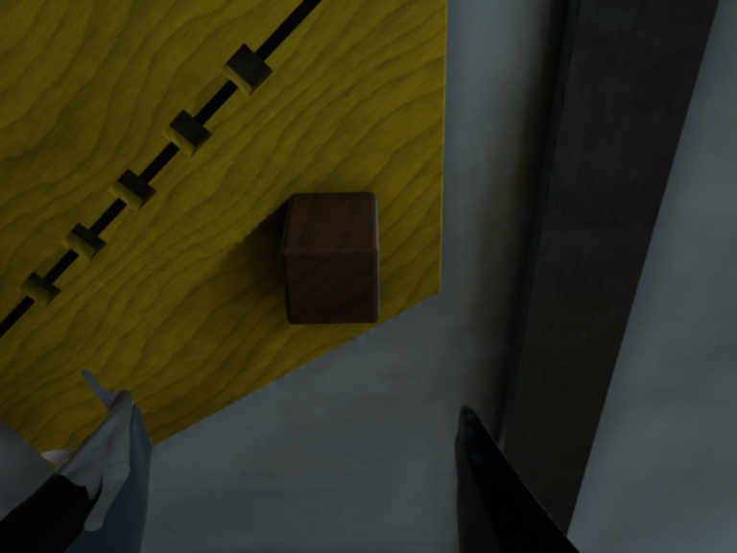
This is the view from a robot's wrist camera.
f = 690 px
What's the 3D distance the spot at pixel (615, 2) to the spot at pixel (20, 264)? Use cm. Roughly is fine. Approximately 15 centimetres.
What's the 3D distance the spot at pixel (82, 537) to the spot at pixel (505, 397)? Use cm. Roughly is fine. Approximately 17 centimetres.
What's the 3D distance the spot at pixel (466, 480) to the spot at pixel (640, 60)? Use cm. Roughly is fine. Approximately 11 centimetres.
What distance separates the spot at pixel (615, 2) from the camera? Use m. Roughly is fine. Maybe 0.15 metres.
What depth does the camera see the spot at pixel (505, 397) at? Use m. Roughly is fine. It's 0.24 metres away.
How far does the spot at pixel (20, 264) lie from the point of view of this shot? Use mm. It's roughly 170 millimetres from the lens.
